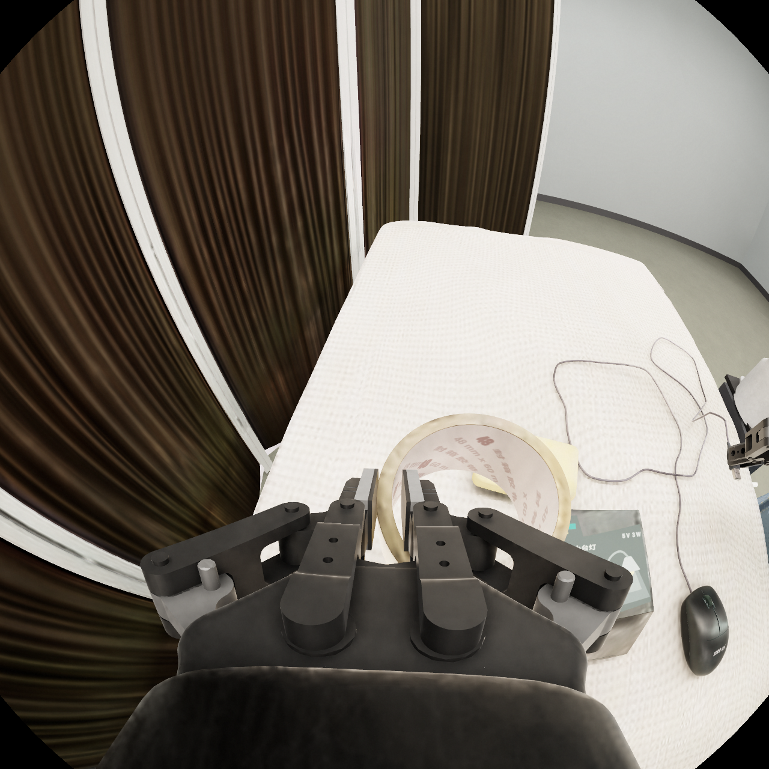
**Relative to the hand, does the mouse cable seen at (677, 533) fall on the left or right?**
right

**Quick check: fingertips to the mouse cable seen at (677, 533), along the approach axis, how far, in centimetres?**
12.0 cm

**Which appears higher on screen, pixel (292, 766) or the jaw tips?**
the jaw tips

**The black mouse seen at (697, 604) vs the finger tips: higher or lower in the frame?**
lower

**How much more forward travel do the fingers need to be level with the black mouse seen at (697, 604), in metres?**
0.036 m

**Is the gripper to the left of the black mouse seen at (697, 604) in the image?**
yes

